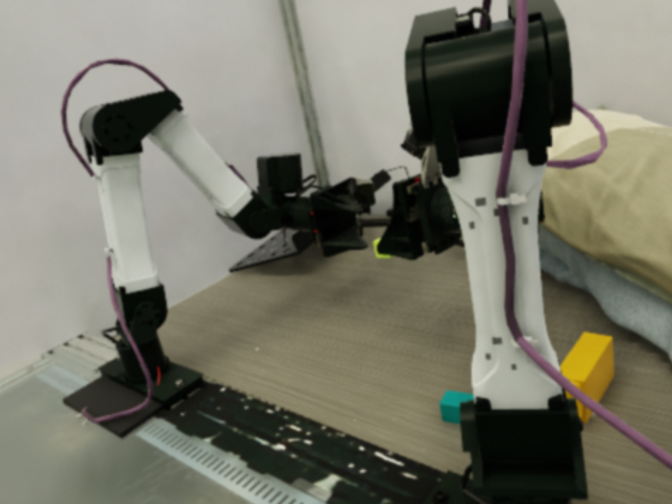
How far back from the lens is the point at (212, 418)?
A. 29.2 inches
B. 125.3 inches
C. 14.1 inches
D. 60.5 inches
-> A. 29.2 inches
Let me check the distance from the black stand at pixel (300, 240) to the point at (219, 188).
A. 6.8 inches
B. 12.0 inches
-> B. 12.0 inches
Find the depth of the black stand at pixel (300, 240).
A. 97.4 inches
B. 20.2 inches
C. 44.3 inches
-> C. 44.3 inches
